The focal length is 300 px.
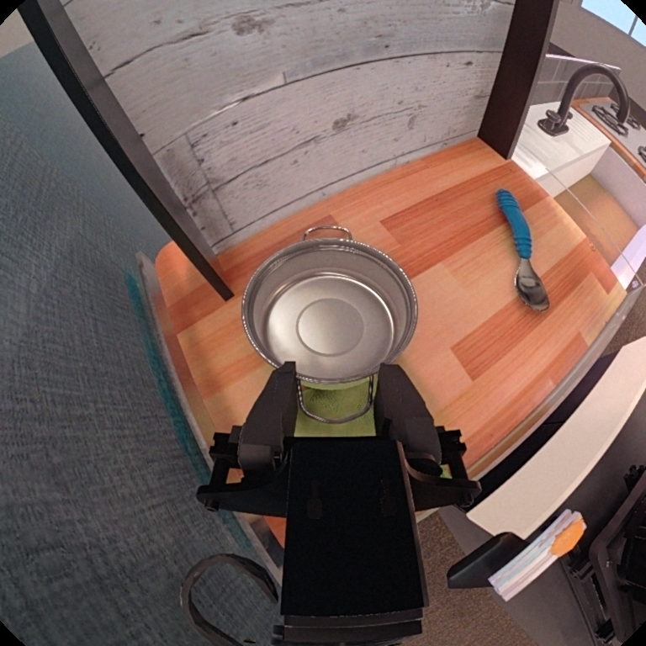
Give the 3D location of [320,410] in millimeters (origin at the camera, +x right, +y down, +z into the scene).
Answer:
(-2, 55, 185)

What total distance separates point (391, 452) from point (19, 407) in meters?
0.15

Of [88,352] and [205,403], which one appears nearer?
[88,352]

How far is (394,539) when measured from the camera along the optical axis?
49 millimetres

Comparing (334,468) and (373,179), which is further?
(373,179)

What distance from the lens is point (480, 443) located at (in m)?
0.18

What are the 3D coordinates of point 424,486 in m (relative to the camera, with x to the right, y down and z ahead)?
(0.031, 0.050, 0.080)

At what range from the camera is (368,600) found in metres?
0.04

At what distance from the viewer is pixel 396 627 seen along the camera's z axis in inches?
1.43

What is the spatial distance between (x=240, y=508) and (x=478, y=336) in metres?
0.19

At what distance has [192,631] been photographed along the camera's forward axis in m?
0.08

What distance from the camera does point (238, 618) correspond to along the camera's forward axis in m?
0.11

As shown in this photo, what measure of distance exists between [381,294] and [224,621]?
227mm

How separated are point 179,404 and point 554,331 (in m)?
0.32

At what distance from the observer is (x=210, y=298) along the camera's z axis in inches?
9.12

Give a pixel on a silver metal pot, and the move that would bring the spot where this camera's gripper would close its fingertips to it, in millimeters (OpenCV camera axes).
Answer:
(323, 309), offset (-6, -36, 55)

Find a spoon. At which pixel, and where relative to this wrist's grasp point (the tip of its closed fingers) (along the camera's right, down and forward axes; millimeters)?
[529,288], offset (166, -56, 68)

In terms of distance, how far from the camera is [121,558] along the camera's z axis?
84 millimetres

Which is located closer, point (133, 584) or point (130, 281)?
point (133, 584)
